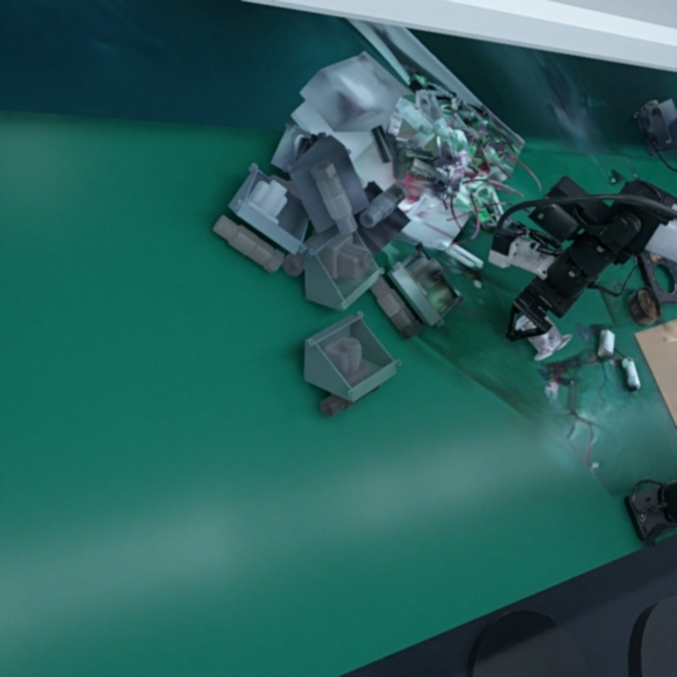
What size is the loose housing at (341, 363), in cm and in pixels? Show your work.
Physical size ~ 9.8 cm
Opposite edges: (312, 383), (378, 340)
Apparent size = sqrt((378 - 312)**2 + (383 - 340)**2) = 79 px
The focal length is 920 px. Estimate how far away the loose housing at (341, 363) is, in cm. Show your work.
Depth = focal length * physical size / apparent size = 920 * 9.8 / 79 = 114.1 cm
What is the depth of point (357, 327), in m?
1.140
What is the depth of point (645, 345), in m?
1.568
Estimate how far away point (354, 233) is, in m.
1.173
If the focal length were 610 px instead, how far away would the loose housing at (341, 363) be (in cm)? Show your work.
Depth = focal length * physical size / apparent size = 610 * 9.8 / 79 = 75.7 cm
